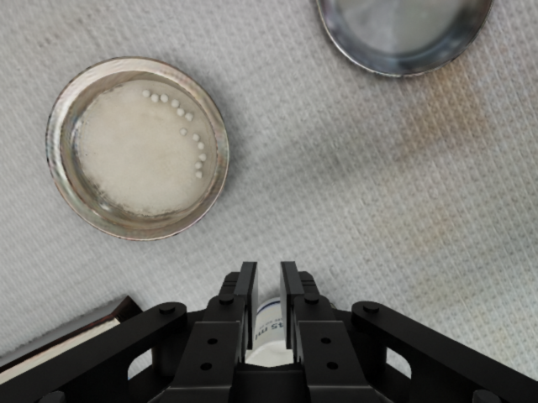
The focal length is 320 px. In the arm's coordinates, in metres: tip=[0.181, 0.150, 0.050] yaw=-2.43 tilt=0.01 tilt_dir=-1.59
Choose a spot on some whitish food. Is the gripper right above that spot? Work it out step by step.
Whitish food: pixel (145, 153)
Where the gripper would land: (267, 219)
Gap right in the image ≈ -0.097 m
Gap up in the image ≈ 0.059 m
Image right, in the arm's axes = (cos(yaw), sin(yaw)) = (cos(-2.43), sin(-2.43)) = (-0.757, -0.653)
Image up, in the arm's axes = (-sin(yaw), cos(yaw)) = (0.653, -0.757)
Move = gap right · image right + gap up · image up = -0.097 · (-0.757, -0.653) + 0.059 · (0.653, -0.757) = (0.112, 0.019) m
Target = tip + move = (0.181, 0.150) + (0.112, 0.019) = (0.293, 0.169) m
Length of the move = √(0.112² + 0.019²) = 0.114 m
Lined up (within 0.02 m)? 0.114 ≥ 0.02, so no
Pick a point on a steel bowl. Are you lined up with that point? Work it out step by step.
Steel bowl: pixel (160, 74)
Where the gripper would land: (267, 219)
Gap right in the image ≈ -0.076 m
Gap up in the image ≈ 0.116 m
Image right, in the arm's axes = (cos(yaw), sin(yaw)) = (cos(-2.43), sin(-2.43)) = (-0.757, -0.653)
Image up, in the arm's axes = (-sin(yaw), cos(yaw)) = (0.653, -0.757)
Move = gap right · image right + gap up · image up = -0.076 · (-0.757, -0.653) + 0.116 · (0.653, -0.757) = (0.133, -0.038) m
Target = tip + move = (0.181, 0.150) + (0.133, -0.038) = (0.314, 0.112) m
Length of the move = √(0.133² + (-0.038)²) = 0.138 m
Lined up (within 0.02 m)? 0.138 ≥ 0.02, so no
